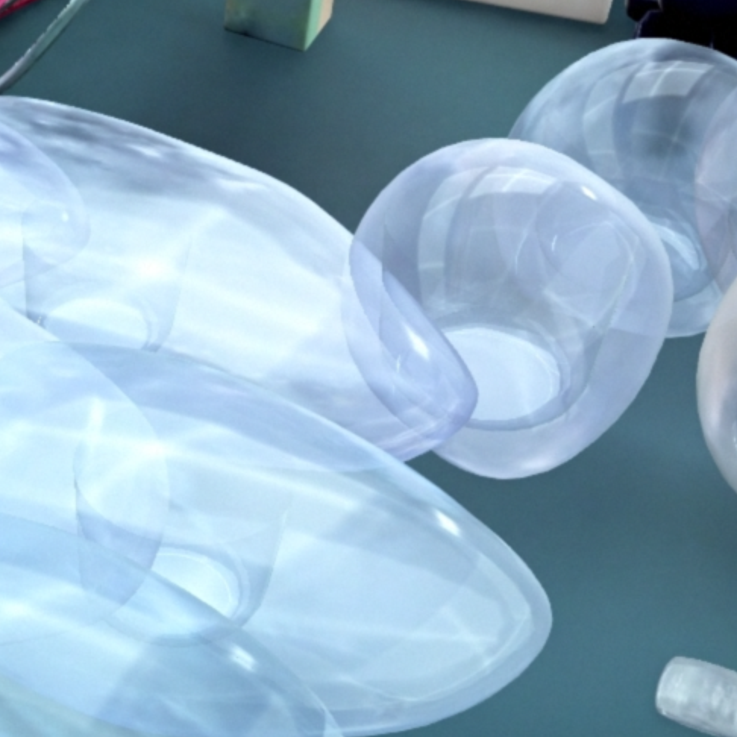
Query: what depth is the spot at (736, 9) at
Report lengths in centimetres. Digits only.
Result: 99.2
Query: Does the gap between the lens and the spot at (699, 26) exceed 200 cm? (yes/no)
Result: No.
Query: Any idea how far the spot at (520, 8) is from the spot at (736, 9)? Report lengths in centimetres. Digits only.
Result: 8.7
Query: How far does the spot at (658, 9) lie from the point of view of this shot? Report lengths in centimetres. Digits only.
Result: 101.1
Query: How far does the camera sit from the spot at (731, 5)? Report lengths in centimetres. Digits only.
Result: 99.0
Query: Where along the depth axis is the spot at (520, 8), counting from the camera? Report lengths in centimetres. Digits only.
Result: 102.1
